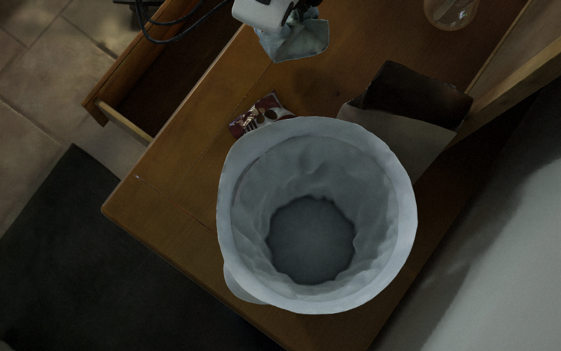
What's the depth of the white bin @ (301, 246) in this frame? Answer in inches. Answer in JSON. Answer: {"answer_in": 43.3}
Which one is more in the foreground, the spot at (554, 31) or the spot at (267, 322)? Answer in JSON. Answer: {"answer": "spot at (554, 31)"}
Ranking the spot at (274, 75) and the spot at (169, 310) by distance from the camera, which comes out farther? Answer in JSON. Answer: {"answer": "spot at (169, 310)"}
What's the distance to the spot at (529, 63) from the camera position? Answer in inches. Answer in JSON. Answer: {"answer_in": 29.5}
The spot at (268, 248) or the spot at (152, 276): which one is nearer the camera? Answer in JSON. Answer: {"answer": "spot at (268, 248)"}
